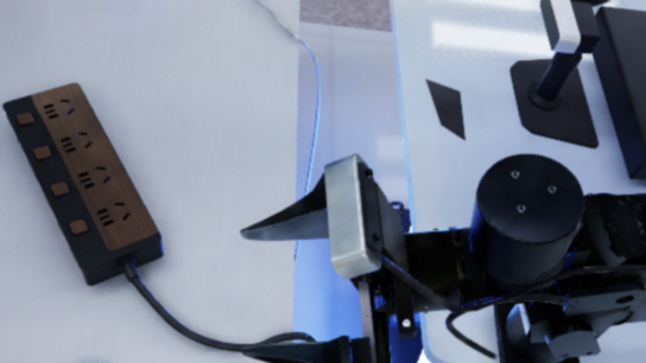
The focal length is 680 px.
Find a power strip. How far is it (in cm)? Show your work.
Location: (83, 195)
Edges: (47, 201), (123, 165)
Size in pixels = √((123 - 47)² + (201 - 165)²) = 84 px
True size ≈ 6.9 cm
Distance from the camera = focal length · true size / size in pixels = 680 · 6.9 / 84 = 55.9 cm
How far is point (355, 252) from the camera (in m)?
0.371
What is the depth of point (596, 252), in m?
0.448
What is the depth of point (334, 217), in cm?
38.8
